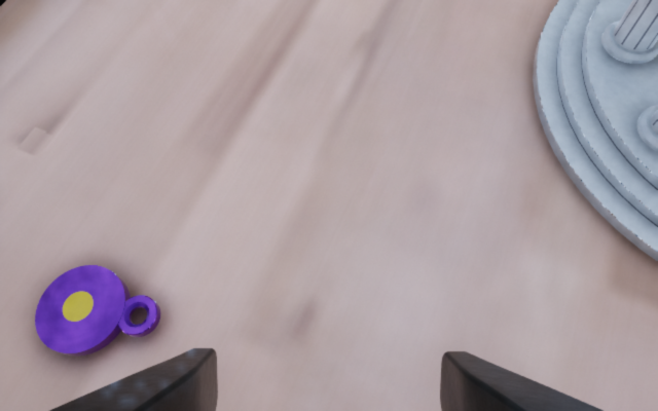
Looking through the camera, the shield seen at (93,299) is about 20.6 centimeters away.
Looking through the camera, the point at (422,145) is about 24.6 centimeters away.
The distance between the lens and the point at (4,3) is 30.9 centimeters.
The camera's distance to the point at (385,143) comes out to 24.7 centimeters.
